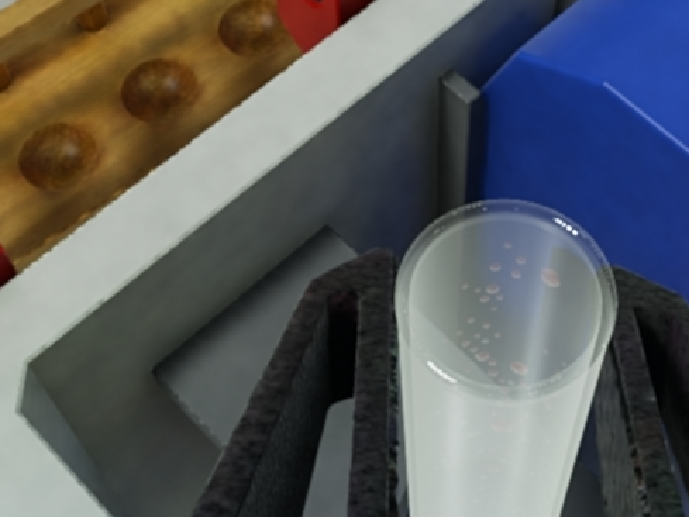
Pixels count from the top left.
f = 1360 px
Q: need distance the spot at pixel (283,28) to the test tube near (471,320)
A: around 232 mm
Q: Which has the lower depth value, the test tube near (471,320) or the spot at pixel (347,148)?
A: the test tube near (471,320)
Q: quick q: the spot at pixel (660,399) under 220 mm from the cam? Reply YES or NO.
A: YES
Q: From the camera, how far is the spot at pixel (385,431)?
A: around 100 mm
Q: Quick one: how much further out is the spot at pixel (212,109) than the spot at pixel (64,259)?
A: around 173 mm
